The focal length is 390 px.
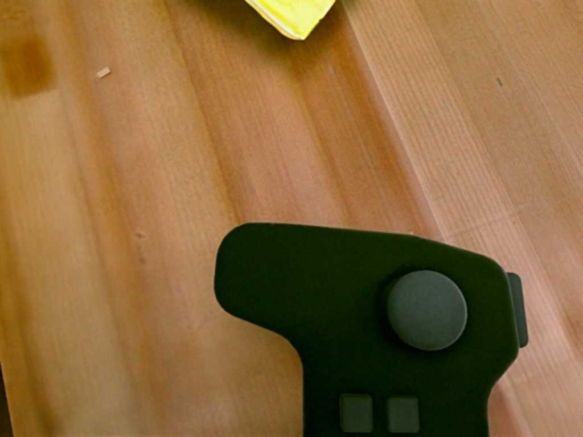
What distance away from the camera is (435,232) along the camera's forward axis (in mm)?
208

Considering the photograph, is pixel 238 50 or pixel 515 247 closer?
pixel 515 247

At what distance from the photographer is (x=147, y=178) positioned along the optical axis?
0.696 ft

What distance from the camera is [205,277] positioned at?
0.659 ft

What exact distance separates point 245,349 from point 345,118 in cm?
13.8

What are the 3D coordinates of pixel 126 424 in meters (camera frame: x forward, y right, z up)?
(0.185, -0.079, -0.099)

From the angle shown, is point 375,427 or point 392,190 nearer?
point 375,427

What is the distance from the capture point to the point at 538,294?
0.202 meters

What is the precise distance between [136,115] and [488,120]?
203 millimetres

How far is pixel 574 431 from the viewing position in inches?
7.41

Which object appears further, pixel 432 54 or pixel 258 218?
pixel 432 54

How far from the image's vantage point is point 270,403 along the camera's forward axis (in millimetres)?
188

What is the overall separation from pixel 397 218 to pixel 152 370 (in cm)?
14.8

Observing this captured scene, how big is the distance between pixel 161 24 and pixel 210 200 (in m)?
0.115

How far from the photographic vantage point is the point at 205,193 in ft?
0.692

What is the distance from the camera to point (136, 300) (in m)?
0.198

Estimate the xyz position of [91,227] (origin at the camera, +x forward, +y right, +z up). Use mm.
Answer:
(206, -107, -5)
